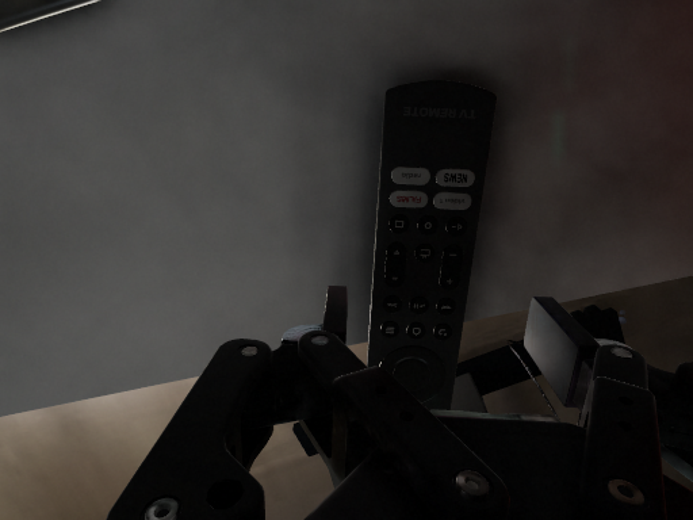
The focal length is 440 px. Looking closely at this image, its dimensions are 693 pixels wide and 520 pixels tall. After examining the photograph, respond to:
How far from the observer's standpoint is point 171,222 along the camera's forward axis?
184mm

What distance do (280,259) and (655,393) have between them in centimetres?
13.6

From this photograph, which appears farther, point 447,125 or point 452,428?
point 447,125

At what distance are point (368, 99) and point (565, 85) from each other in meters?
0.073

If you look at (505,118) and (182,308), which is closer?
(505,118)

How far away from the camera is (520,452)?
8.7 cm

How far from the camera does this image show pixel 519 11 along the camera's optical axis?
0.509 ft

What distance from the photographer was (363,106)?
0.167m

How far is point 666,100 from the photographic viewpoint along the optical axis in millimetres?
164

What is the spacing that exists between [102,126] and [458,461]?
0.172 meters

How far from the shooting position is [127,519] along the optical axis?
0.221ft

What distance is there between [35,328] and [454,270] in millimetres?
190

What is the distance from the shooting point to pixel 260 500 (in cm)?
7.2

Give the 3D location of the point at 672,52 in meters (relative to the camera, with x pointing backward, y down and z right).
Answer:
(-0.159, -0.075, 0.117)

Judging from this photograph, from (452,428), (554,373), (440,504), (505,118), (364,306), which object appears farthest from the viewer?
(364,306)

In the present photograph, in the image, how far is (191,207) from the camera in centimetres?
18.2

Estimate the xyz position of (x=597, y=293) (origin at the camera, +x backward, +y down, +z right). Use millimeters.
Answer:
(-192, 14, 109)
